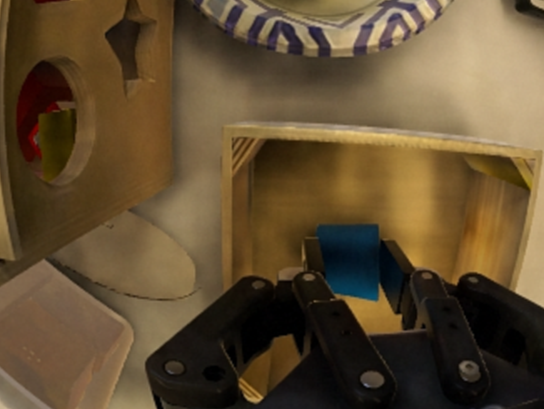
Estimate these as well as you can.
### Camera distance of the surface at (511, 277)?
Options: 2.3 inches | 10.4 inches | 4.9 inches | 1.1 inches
4.9 inches

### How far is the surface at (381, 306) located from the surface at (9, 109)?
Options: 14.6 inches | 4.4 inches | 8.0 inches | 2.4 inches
8.0 inches

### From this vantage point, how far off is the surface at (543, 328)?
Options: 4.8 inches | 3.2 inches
3.2 inches

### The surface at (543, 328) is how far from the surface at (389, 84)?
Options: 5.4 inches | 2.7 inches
5.4 inches

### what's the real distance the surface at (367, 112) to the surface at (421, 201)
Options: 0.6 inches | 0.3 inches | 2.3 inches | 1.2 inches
2.3 inches

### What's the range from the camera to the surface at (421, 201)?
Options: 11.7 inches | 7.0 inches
7.0 inches

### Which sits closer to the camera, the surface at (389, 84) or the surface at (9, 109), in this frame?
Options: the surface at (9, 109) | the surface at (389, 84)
the surface at (9, 109)

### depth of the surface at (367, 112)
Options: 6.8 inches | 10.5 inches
6.8 inches

